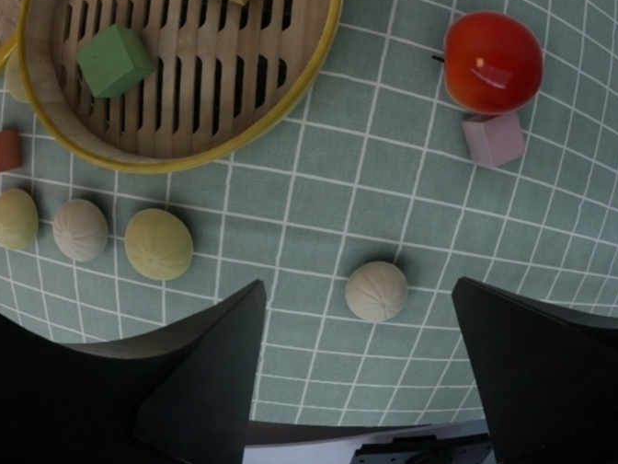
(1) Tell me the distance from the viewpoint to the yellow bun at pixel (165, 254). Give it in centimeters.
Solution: 23.5 cm
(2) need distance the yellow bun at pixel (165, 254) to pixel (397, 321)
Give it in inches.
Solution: 8.1 in
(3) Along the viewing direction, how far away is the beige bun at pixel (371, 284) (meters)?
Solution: 0.253 m
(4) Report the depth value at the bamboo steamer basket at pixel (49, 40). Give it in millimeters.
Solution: 183 mm
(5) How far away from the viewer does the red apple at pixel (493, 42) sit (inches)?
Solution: 6.3 in
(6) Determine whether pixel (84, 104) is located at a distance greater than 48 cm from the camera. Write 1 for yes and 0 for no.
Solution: 0
